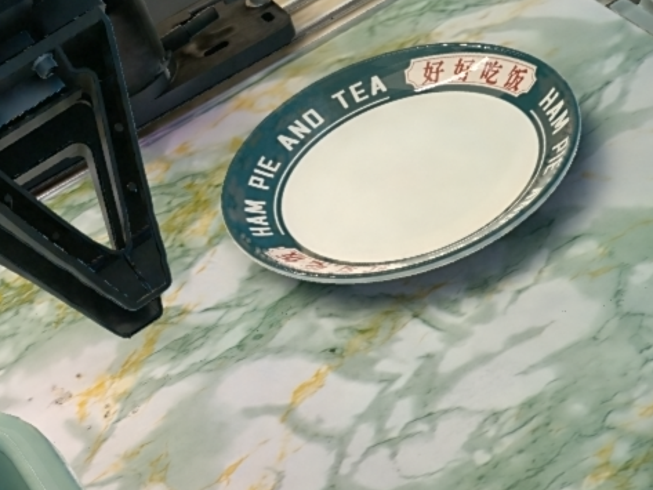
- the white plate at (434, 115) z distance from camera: 106.2 cm
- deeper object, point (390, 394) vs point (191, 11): point (191, 11)
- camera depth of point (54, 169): 112.4 cm
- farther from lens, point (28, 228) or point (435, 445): point (435, 445)
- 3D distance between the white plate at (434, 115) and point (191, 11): 17.8 cm
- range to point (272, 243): 100.8 cm
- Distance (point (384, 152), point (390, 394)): 17.2 cm
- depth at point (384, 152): 105.0 cm
